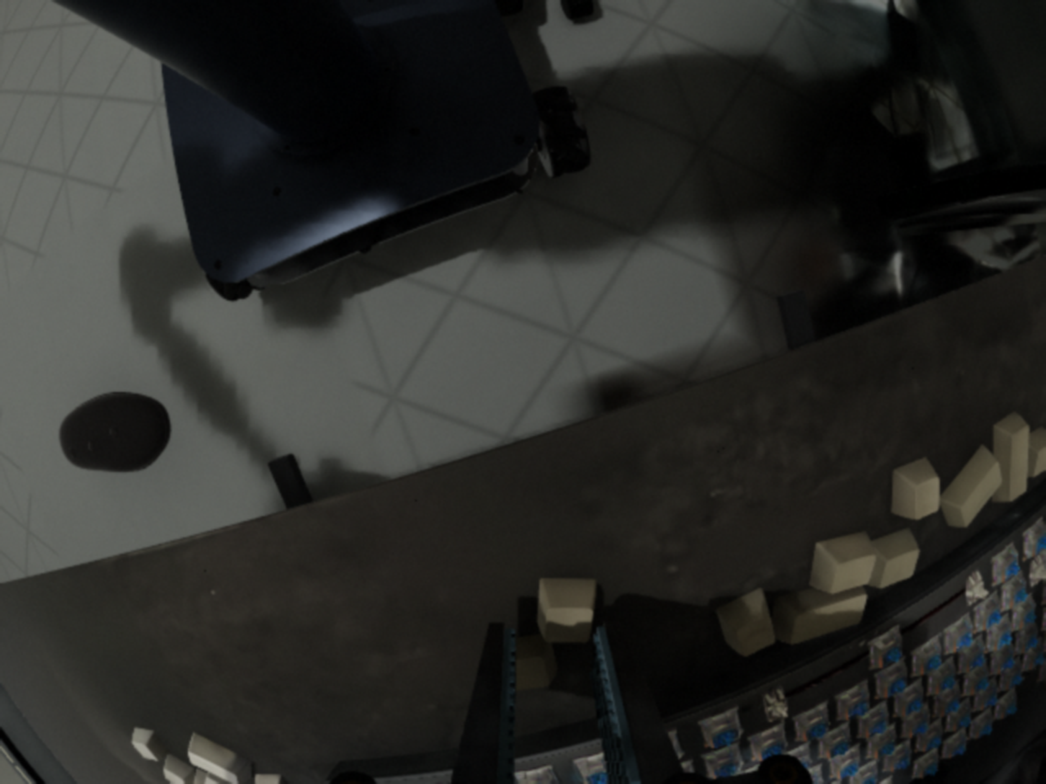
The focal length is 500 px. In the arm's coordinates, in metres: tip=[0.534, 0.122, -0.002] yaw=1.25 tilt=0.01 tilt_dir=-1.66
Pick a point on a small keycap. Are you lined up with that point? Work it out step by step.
Small keycap: pixel (569, 613)
Going straight down, the gripper lands at: (552, 637)
Offset right in the image ≈ 0.004 m
Offset up in the image ≈ 0.010 m
Image right, in the arm's axes = (cos(yaw), sin(yaw)) = (cos(1.25), sin(1.25)) = (0.315, 0.949)
Image up, in the arm's axes = (-sin(yaw), cos(yaw)) = (-0.949, 0.315)
Move = offset right × image right + offset up × image up = 0.004 × (0.315, 0.949) + 0.010 × (-0.949, 0.315) = (-0.008, 0.007) m
New position = tip + move = (0.534, 0.122) + (-0.008, 0.007) = (0.526, 0.129) m
Length of the move = √((-0.008)² + 0.007²) = 0.011 m
Lined up (within 0.02 m)? 0.011 < 0.02, so yes
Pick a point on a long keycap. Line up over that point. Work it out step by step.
Long keycap: pixel (796, 610)
Going straight down, the gripper lands at: (552, 637)
Offset right in the image ≈ 0.087 m
Offset up in the image ≈ 0.001 m
Image right, in the arm's axes = (cos(yaw), sin(yaw)) = (cos(1.25), sin(1.25)) = (0.315, 0.949)
Image up, in the arm's axes = (-sin(yaw), cos(yaw)) = (-0.949, 0.315)
Move = offset right × image right + offset up × image up = 0.087 × (0.315, 0.949) + 0.001 × (-0.949, 0.315) = (0.026, 0.083) m
New position = tip + move = (0.534, 0.122) + (0.026, 0.083) = (0.560, 0.205) m
Length of the move = √(0.026² + 0.083²) = 0.087 m
Lined up already (within 0.02 m)? 0.087 ≥ 0.02, so no
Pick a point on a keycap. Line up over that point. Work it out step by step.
Keycap: pixel (968, 502)
Going straight down, the gripper lands at: (552, 637)
Offset right in the image ≈ 0.166 m
Offset up in the image ≈ 0.036 m
Image right, in the arm's axes = (cos(yaw), sin(yaw)) = (cos(1.25), sin(1.25)) = (0.315, 0.949)
Image up, in the arm's axes = (-sin(yaw), cos(yaw)) = (-0.949, 0.315)
Move = offset right × image right + offset up × image up = 0.166 × (0.315, 0.949) + 0.036 × (-0.949, 0.315) = (0.018, 0.169) m
New position = tip + move = (0.534, 0.122) + (0.018, 0.169) = (0.552, 0.291) m
Length of the move = √(0.018² + 0.169²) = 0.170 m
Lined up already (within 0.02 m)? 0.170 ≥ 0.02, so no
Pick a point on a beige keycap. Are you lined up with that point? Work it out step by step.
Beige keycap: pixel (907, 482)
Going straight down, the gripper lands at: (552, 637)
Offset right in the image ≈ 0.128 m
Offset up in the image ≈ 0.046 m
Image right, in the arm's axes = (cos(yaw), sin(yaw)) = (cos(1.25), sin(1.25)) = (0.315, 0.949)
Image up, in the arm's axes = (-sin(yaw), cos(yaw)) = (-0.949, 0.315)
Move = offset right × image right + offset up × image up = 0.128 × (0.315, 0.949) + 0.046 × (-0.949, 0.315) = (-0.003, 0.136) m
New position = tip + move = (0.534, 0.122) + (-0.003, 0.136) = (0.531, 0.258) m
Length of the move = √((-0.003)² + 0.136²) = 0.136 m
Lined up (within 0.02 m)? 0.136 ≥ 0.02, so no
